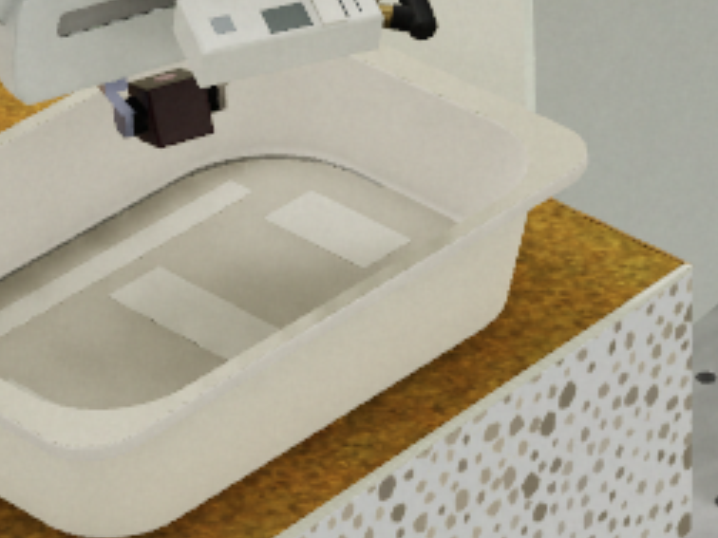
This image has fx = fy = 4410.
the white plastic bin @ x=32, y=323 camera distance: 2.57 m
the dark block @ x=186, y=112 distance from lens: 2.56 m
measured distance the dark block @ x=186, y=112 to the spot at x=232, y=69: 0.14 m
